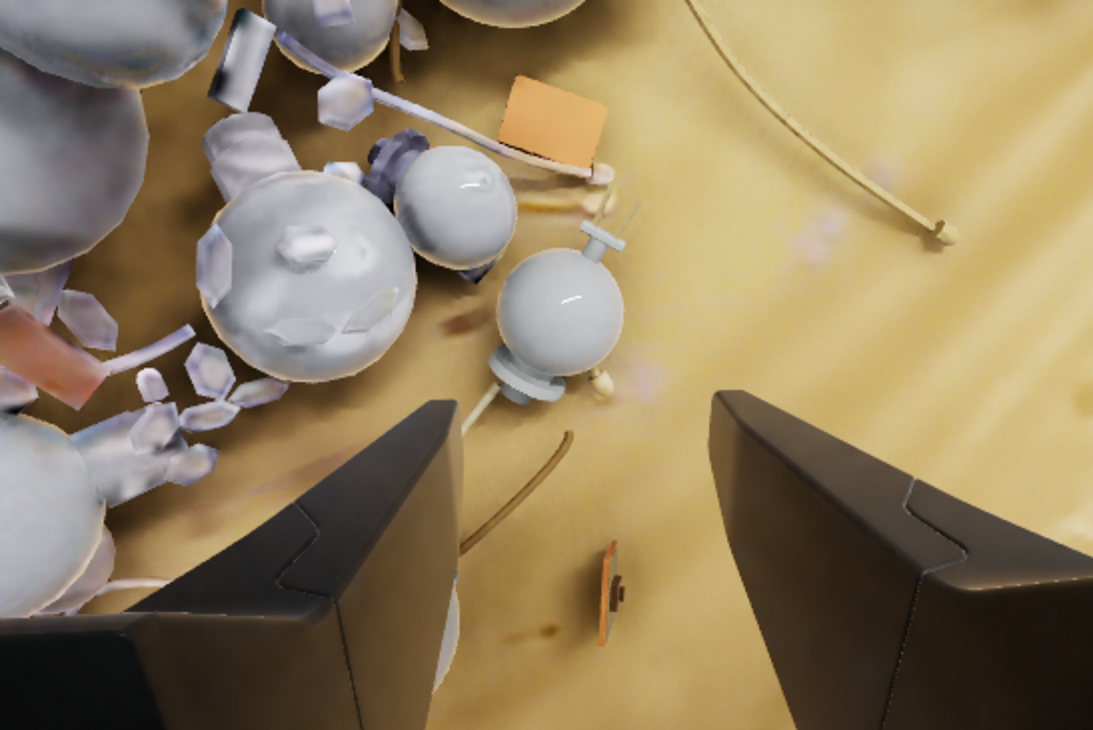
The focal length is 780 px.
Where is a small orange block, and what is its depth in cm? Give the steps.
Location: (542, 121)
Endpoints: (505, 107), (598, 138)
Span in the image = √((598 − 505)² + (138 − 107)²) = 98 px
Actual span ≈ 1.9 cm
Depth = focal length × actual span ÷ span in the image = 780 × 1.9 ÷ 98 = 15.1 cm
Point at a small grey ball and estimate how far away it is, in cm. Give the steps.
Location: (556, 307)
Endpoints: (497, 300), (619, 334)
Span in the image = √((619 − 497)² + (334 − 300)²) = 127 px
Actual span ≈ 2.3 cm
Depth = focal length × actual span ÷ span in the image = 780 × 2.3 ÷ 127 = 14.1 cm
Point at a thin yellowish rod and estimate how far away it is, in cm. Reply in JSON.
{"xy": [940, 231], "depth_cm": 15.9}
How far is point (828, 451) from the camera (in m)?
0.085
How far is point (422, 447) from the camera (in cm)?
8.8
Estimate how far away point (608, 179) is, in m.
0.155
